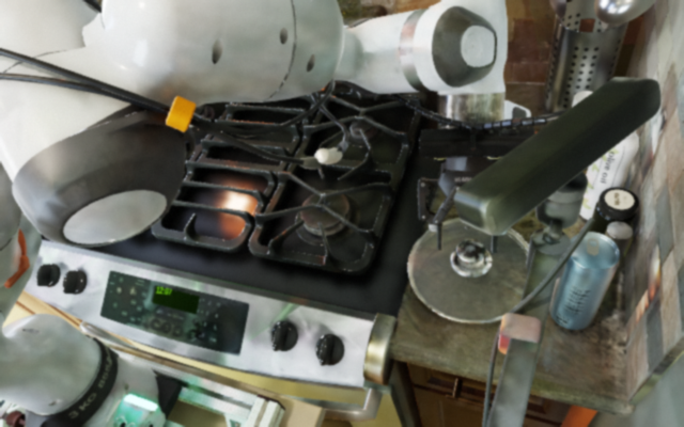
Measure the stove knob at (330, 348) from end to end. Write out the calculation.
Real size ≈ 4.9 cm
Endpoints: (330, 334), (330, 366)
Apparent size = 366 − 334 = 32 px
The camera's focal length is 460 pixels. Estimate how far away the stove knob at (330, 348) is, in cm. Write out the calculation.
Depth = focal length × real size ÷ apparent size = 460 × 4.9 ÷ 32 = 70.4 cm
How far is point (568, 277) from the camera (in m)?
0.55
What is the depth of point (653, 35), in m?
0.71
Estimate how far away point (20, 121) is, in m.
0.29
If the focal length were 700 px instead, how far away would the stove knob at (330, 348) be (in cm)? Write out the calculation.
Depth = focal length × real size ÷ apparent size = 700 × 4.9 ÷ 32 = 107.2 cm
